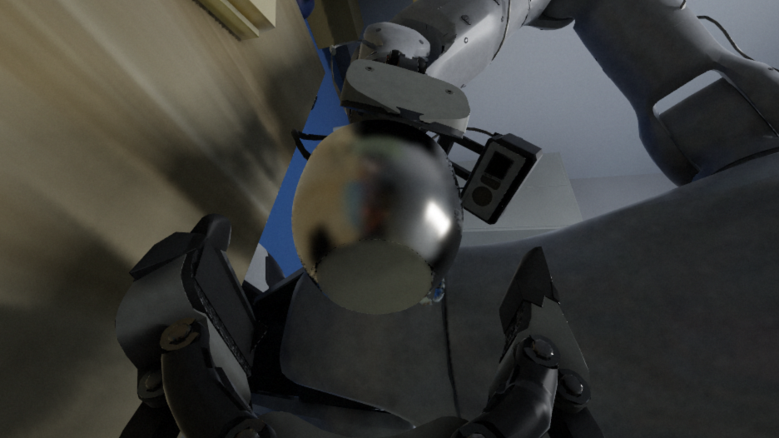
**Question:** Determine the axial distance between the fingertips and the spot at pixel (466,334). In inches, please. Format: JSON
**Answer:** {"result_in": 1.7}

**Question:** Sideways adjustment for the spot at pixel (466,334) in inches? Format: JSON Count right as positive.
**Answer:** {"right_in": 3.1}

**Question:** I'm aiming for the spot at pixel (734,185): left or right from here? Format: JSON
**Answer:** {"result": "right"}

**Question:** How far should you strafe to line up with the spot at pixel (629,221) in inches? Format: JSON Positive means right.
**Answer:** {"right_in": 9.1}

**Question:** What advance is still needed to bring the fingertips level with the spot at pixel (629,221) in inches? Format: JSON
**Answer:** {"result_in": 4.7}

